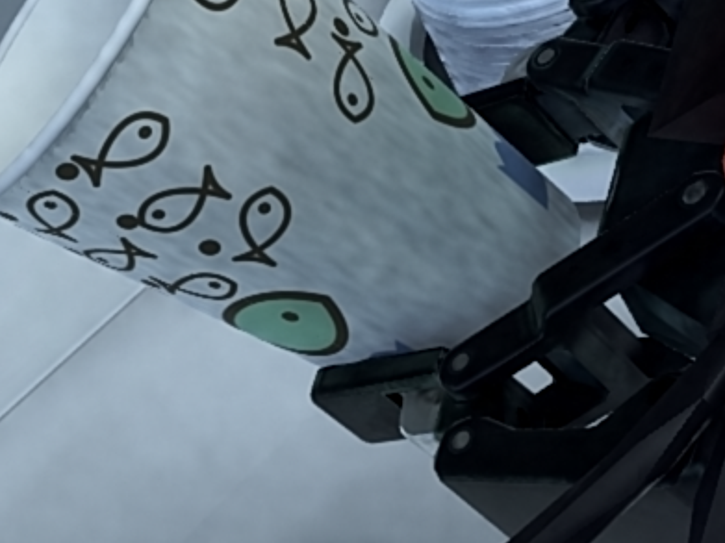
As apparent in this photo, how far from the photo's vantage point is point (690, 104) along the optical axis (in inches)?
9.30

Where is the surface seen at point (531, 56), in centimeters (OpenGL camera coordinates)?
(3.6, 4.6, -42.0)

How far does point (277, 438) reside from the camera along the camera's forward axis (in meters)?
0.651

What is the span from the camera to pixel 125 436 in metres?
0.682

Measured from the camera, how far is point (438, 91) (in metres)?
0.399

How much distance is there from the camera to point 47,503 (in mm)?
669

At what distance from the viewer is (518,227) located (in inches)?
15.76

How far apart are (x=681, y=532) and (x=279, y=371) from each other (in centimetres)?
34.9

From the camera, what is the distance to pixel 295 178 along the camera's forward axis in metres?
0.371

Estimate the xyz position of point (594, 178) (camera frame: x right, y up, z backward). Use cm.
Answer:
(7.7, 3.1, -66.2)

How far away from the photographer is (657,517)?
0.338 m

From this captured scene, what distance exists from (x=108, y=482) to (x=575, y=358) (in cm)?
32.5

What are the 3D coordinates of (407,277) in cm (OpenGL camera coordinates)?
(0.9, -0.1, -38.8)

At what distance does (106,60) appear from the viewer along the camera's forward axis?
1.135 feet
